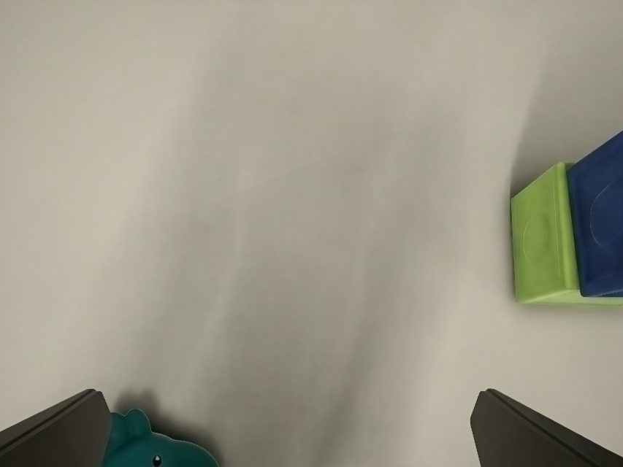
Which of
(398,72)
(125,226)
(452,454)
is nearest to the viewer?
(452,454)

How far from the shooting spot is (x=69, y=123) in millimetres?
289

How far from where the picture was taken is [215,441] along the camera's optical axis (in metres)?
0.26

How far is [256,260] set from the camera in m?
0.28

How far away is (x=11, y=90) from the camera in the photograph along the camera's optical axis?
11.51 inches

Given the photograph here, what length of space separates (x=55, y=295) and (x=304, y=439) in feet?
0.46

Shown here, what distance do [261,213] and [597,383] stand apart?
18.2 centimetres

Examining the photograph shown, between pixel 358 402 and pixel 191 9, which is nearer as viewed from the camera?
pixel 358 402

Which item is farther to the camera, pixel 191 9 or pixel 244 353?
pixel 191 9

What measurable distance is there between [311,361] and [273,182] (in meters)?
0.09

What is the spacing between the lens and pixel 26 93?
0.959 feet

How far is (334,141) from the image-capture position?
0.954ft

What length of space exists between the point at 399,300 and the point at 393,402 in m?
0.05

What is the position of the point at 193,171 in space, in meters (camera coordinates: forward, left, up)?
(0.285, 0.061, 0.032)

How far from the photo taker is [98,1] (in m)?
0.31

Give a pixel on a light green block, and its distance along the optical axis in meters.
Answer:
[533, 254], 0.253 meters

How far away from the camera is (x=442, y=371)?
0.870ft

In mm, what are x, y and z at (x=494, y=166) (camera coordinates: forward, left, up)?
(290, -96, 35)
